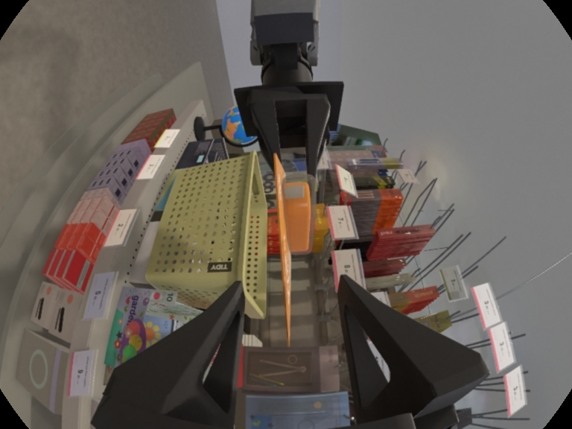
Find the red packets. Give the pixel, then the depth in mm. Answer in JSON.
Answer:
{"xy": [403, 232], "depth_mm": 472}

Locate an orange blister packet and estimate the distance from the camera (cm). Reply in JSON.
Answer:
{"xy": [293, 220], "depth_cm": 15.0}

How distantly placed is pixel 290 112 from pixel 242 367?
0.534m

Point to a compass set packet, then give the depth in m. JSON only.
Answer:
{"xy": [280, 360], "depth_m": 0.464}

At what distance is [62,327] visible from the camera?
0.266m

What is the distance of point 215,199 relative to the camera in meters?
0.401

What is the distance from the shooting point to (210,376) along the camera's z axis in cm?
7.8

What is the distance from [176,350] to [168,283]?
325 millimetres

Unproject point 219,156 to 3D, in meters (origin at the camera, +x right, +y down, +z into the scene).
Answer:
(-0.206, -0.181, 0.679)

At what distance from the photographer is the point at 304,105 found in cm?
18.4

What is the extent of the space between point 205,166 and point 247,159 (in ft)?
0.349

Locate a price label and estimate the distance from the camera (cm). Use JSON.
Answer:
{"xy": [337, 214], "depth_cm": 50.4}

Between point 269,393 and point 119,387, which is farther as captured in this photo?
point 269,393

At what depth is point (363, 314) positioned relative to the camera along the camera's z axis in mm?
72

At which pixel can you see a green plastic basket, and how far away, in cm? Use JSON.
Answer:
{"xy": [182, 284], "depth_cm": 32.0}

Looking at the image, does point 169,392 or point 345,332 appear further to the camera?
point 345,332

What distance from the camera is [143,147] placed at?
642 mm

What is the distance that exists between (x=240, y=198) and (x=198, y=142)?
1.141 feet

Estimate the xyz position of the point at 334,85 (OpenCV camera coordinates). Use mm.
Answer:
(45, -119, 186)

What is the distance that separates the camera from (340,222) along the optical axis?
48.9cm

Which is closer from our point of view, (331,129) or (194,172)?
(331,129)

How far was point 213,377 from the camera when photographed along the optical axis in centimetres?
7.8
